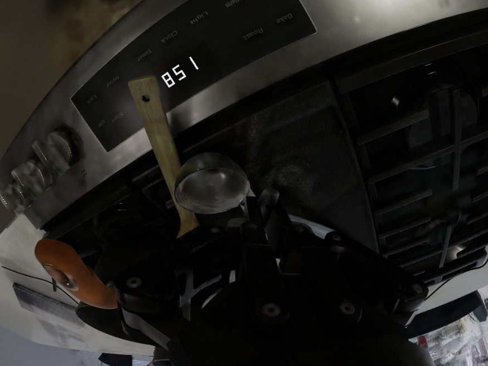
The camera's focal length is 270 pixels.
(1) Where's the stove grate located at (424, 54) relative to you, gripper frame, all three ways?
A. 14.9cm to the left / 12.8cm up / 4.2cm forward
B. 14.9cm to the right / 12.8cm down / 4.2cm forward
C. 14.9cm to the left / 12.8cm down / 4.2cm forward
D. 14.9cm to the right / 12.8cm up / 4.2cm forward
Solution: D
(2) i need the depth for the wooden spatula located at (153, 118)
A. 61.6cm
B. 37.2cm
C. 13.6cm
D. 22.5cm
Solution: D
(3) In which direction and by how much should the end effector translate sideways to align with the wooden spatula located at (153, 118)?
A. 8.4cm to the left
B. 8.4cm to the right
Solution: A
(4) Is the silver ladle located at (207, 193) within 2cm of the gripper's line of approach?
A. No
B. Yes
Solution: A
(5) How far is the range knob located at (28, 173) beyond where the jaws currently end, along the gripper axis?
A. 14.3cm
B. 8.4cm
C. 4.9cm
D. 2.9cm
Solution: A
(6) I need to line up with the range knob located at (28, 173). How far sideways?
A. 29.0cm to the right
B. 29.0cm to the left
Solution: B
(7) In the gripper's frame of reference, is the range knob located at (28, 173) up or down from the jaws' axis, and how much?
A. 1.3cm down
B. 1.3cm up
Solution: A
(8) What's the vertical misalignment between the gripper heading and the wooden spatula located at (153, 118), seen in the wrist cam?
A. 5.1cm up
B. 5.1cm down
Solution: A
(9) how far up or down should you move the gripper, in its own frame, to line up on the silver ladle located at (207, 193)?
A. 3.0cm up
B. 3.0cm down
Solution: B
